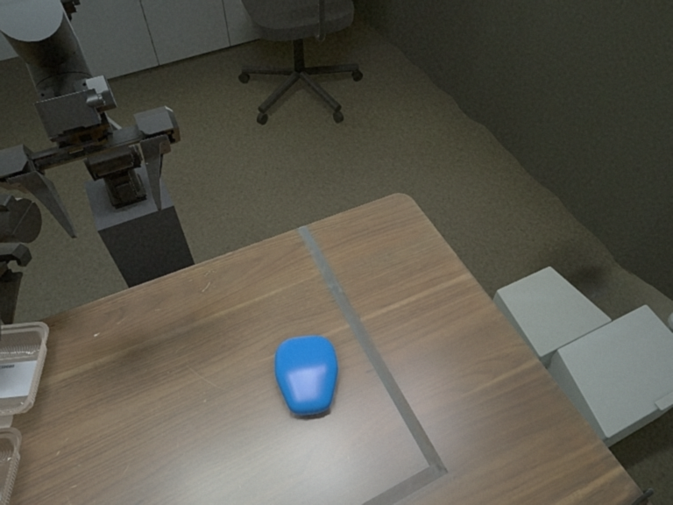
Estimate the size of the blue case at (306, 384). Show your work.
Real span ≈ 11.4 cm
Opposite edges: (306, 336), (306, 414)
Span in pixels = 414 - 336 = 78 px
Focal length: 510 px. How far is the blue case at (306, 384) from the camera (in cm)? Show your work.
Distance from the camera = focal length * real span / span in pixels = 510 * 11.4 / 78 = 74.5 cm
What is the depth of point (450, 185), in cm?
222.9
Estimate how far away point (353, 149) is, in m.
2.37
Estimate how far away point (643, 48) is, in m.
1.62
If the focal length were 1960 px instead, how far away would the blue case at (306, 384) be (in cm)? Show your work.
Distance from the camera = focal length * real span / span in pixels = 1960 * 11.4 / 78 = 286.5 cm
